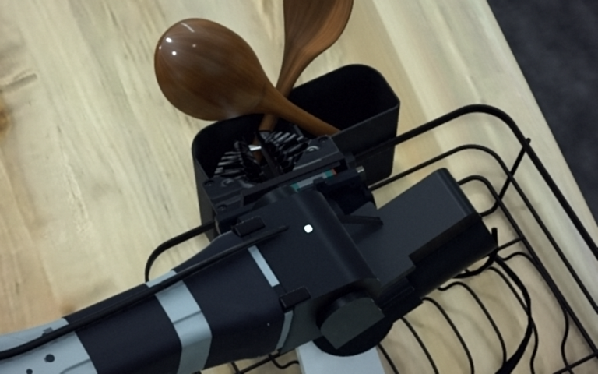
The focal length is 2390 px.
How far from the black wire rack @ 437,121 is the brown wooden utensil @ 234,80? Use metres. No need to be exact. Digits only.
0.2

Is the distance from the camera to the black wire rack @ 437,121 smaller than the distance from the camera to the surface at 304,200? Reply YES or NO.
NO.

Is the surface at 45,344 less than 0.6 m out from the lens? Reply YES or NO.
NO.

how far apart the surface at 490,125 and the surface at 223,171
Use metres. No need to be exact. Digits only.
0.3

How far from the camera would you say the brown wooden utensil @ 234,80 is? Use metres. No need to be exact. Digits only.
1.6

